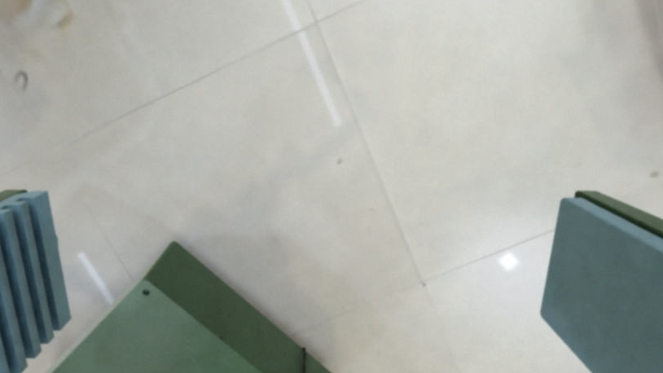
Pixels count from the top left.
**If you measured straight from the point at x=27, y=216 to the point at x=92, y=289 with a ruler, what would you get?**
1.138 meters

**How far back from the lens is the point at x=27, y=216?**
0.070 meters

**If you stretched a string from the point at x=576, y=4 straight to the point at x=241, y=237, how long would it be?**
0.822 meters

